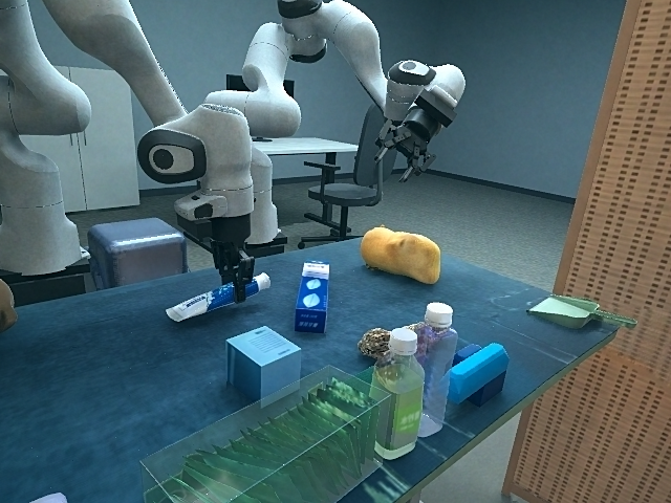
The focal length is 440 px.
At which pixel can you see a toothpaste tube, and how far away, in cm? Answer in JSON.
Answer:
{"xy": [211, 300], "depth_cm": 79.8}

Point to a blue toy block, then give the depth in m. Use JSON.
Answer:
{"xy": [475, 384], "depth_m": 0.597}

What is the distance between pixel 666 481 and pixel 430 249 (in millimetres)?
808

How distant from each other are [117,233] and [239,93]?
48.1 centimetres

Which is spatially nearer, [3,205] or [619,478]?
[3,205]

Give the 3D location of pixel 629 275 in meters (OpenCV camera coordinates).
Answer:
(0.674, 0.054, 1.010)

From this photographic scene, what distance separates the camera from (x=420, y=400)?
518 millimetres

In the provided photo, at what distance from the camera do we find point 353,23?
1.129 metres

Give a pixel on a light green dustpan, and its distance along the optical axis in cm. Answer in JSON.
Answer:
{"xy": [586, 310], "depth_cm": 95.6}

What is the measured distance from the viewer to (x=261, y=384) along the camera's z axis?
583 mm

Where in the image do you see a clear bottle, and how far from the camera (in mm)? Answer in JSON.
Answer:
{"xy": [408, 373], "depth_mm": 496}

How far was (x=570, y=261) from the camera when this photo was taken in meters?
1.092

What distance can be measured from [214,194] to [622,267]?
3.015 feet

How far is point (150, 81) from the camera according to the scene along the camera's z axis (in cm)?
75.7

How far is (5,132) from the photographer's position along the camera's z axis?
842mm

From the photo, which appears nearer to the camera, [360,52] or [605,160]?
[605,160]

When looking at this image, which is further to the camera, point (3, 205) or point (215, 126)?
point (3, 205)

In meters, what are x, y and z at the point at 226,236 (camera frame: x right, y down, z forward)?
(-0.188, -0.026, 0.763)

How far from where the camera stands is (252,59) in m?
1.153

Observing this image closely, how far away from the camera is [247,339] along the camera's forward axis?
0.634 meters

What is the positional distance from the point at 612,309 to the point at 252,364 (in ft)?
2.952
